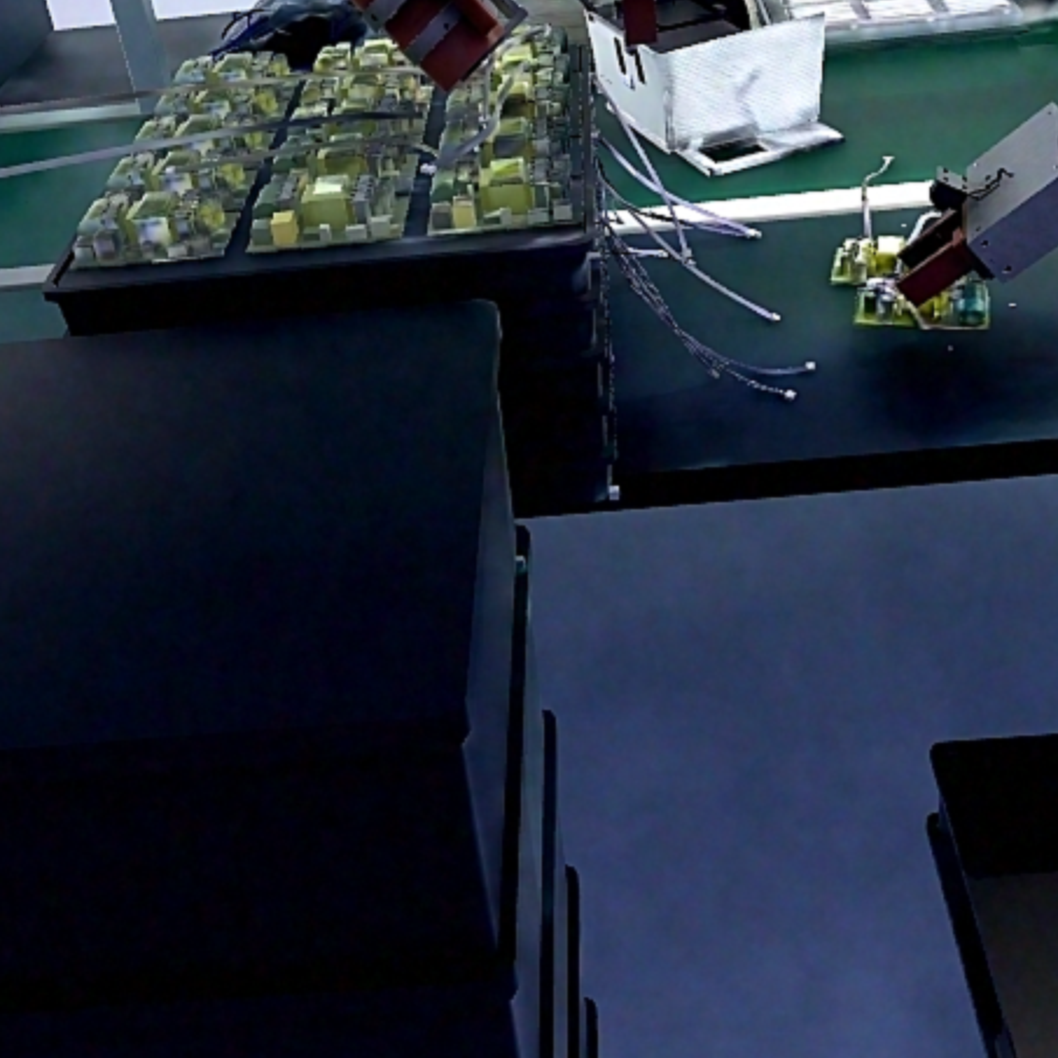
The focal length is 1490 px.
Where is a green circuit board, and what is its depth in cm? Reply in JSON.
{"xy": [958, 302], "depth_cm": 117.2}
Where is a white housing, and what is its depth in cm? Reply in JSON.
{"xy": [706, 57], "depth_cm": 153.4}
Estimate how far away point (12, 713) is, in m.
0.678
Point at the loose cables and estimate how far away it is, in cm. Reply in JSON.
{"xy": [699, 225], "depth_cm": 140.9}
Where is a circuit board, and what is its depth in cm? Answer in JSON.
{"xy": [503, 206], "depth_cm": 101.0}
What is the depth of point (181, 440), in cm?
86.4
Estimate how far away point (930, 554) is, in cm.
217.3
